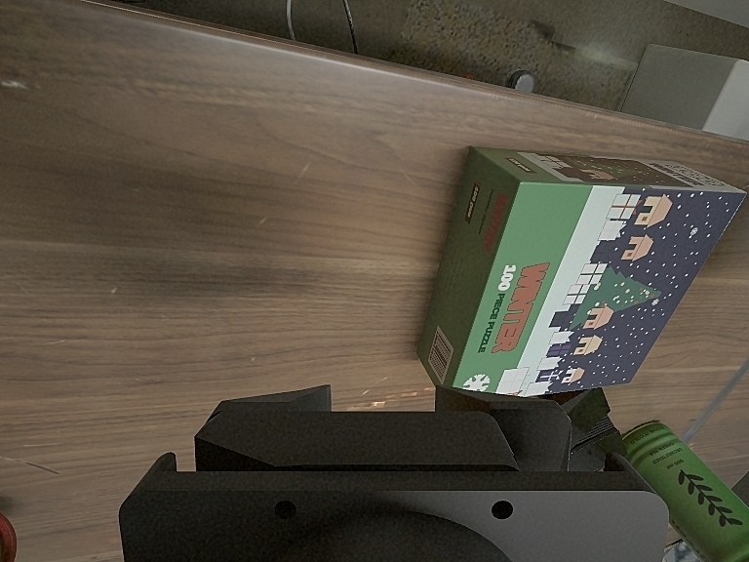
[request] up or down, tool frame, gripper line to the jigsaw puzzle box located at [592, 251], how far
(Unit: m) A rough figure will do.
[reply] Up 0.05 metres.
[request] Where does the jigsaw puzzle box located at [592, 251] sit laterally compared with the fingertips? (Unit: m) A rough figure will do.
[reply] Right 0.12 metres.
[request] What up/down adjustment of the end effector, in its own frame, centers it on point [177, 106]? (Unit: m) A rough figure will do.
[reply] Up 0.12 metres.
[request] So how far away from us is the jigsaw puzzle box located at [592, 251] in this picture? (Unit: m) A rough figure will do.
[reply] 0.26 metres.
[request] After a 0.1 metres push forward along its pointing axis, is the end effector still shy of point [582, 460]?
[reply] Yes.
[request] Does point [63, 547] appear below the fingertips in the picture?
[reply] Yes.
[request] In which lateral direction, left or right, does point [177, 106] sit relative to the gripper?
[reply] Left.
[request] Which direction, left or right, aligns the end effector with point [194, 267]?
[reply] Left.
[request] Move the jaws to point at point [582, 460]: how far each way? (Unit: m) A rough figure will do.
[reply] Right 0.20 metres / down 0.17 metres.
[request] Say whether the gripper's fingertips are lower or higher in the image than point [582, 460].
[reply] Higher.
